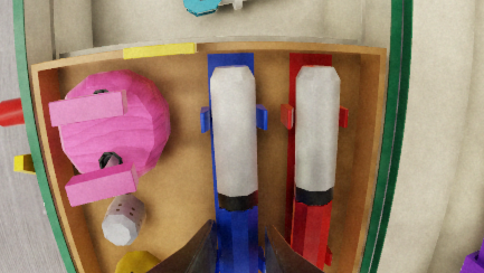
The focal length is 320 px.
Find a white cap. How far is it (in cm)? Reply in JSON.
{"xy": [309, 154], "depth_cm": 12.9}
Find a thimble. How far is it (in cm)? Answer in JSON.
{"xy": [132, 218], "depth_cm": 12.9}
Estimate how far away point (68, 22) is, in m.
0.13
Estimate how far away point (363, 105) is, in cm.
13.4
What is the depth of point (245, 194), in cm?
13.1
